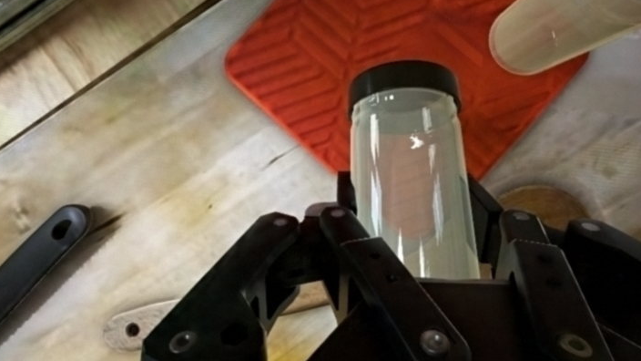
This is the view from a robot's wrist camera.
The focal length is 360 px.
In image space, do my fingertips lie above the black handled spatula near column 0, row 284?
yes
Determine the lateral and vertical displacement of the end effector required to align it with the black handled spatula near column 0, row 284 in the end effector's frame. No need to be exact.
left by 10 inches / down by 3 inches
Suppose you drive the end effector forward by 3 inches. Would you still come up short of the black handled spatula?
no
